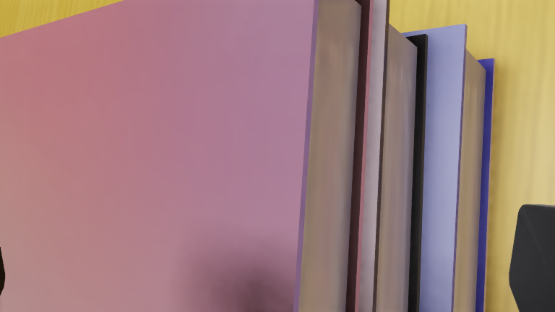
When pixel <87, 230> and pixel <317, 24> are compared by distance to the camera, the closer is pixel <317, 24>.
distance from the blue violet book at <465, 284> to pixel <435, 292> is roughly 0.020 m
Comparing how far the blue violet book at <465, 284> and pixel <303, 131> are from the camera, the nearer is pixel <303, 131>.
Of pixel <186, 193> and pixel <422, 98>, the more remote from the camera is pixel <422, 98>.
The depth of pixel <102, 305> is 0.151 m.
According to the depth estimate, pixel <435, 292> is 0.160 m from the camera.
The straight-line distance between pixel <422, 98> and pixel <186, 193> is 0.076 m.
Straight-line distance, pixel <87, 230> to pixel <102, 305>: 0.022 m.
